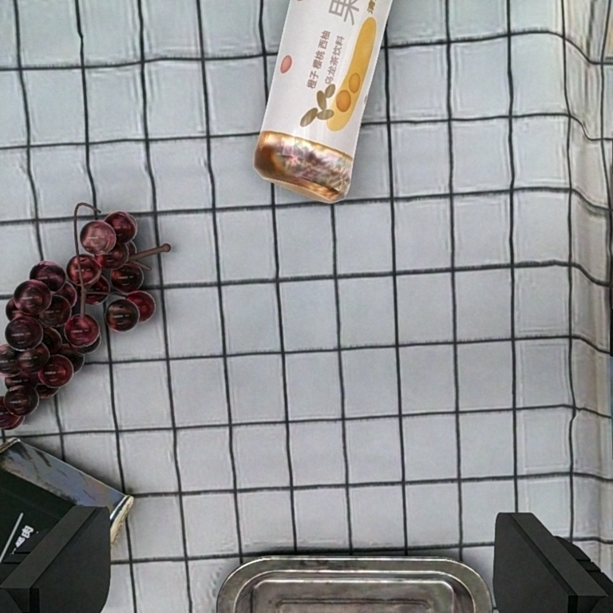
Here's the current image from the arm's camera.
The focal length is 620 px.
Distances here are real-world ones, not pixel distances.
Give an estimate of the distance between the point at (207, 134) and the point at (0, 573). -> Approximately 321 mm.
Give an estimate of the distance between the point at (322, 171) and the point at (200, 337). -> Approximately 143 mm.
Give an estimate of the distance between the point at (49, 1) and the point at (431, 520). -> Approximately 416 mm.
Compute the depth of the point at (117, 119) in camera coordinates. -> Approximately 389 mm.
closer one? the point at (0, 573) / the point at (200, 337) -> The point at (0, 573).
